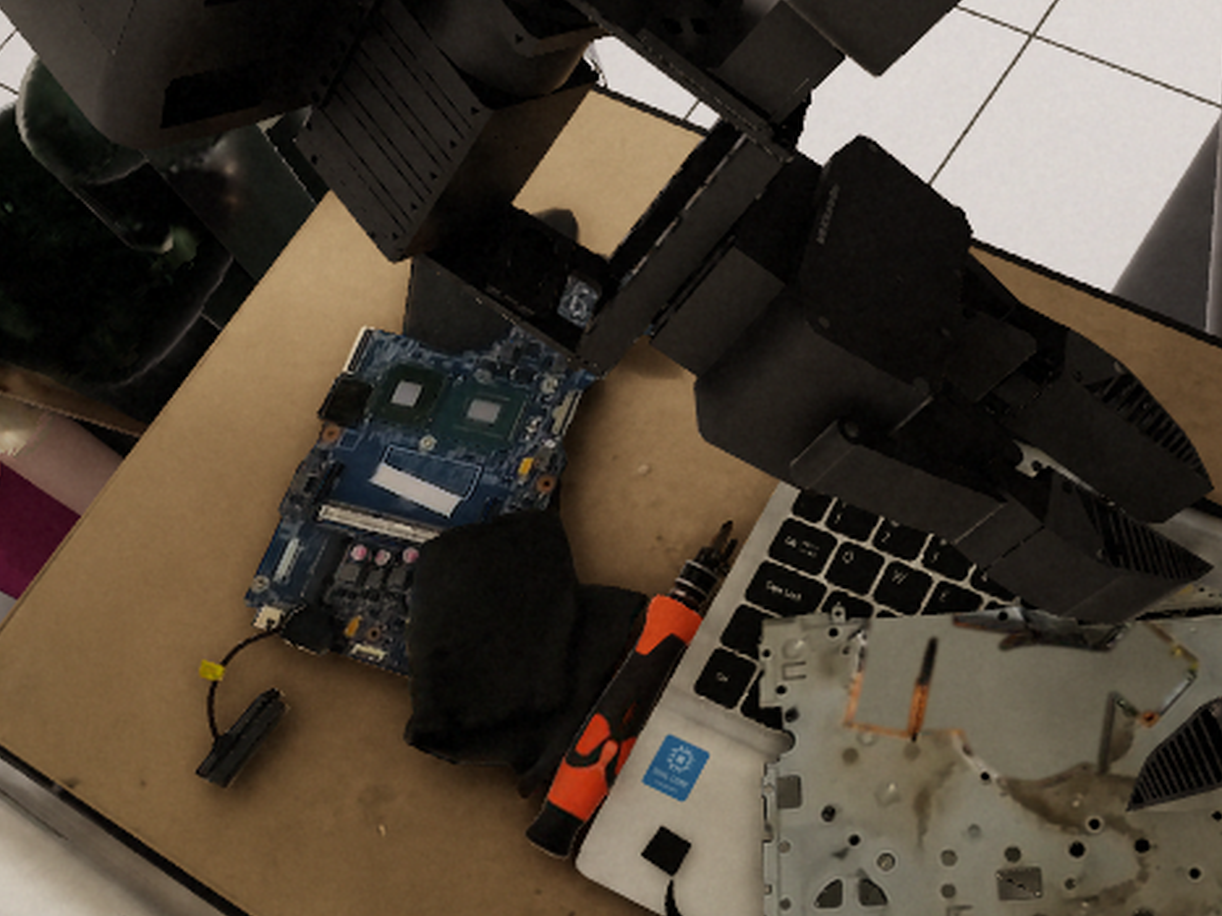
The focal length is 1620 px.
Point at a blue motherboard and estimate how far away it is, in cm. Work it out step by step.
Position in the image: (493, 425)
Edge pixels: (345, 655), (481, 351)
Span in the image = √((481 - 345)² + (655 - 351)²) = 333 px
True span ≈ 12.8 cm
Distance = focal length · true span / span in the image = 1620 · 12.8 / 333 = 62.3 cm
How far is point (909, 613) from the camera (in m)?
0.550
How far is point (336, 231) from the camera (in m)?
0.670
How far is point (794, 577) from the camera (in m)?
0.562
